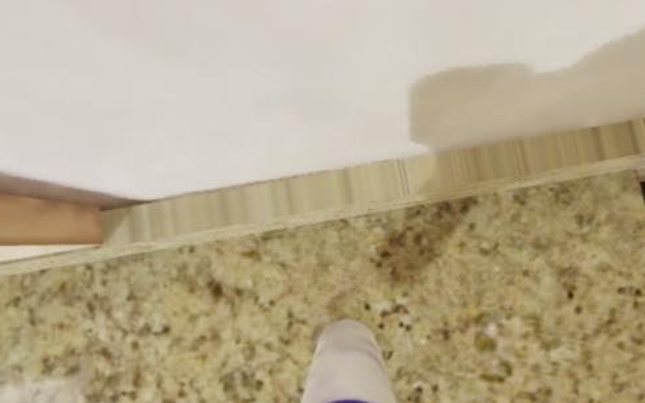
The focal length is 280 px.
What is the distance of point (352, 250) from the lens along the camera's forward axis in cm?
19.8

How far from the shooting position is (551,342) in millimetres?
177

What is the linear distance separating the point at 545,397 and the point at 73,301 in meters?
0.333

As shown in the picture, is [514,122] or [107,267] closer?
[514,122]

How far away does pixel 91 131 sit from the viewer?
0.069m

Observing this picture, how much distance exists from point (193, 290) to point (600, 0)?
230 millimetres

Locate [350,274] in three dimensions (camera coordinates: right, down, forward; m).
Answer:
(0.022, 0.052, 0.196)

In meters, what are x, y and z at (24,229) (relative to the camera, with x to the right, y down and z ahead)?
(-0.097, 0.010, 0.102)

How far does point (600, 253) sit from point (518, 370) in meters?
0.101

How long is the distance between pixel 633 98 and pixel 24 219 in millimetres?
213

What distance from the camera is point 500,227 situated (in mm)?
191

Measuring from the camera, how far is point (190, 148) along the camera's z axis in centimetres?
8.6

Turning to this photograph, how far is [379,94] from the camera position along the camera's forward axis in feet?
0.226

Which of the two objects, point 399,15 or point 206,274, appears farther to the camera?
point 206,274

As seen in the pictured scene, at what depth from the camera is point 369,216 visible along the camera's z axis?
20.1 cm

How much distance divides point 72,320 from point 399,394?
0.233 metres

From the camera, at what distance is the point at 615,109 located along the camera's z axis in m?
0.103

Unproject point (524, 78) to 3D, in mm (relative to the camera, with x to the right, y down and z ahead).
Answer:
(52, -31, 70)

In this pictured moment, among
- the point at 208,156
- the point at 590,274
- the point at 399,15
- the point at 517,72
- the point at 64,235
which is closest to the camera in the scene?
the point at 399,15

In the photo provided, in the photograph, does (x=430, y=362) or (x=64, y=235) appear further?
(x=430, y=362)

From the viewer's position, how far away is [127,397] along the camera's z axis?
19.8 cm

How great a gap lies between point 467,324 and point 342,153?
0.516 ft

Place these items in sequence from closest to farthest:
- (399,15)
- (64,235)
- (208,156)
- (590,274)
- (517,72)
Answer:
1. (399,15)
2. (517,72)
3. (208,156)
4. (64,235)
5. (590,274)
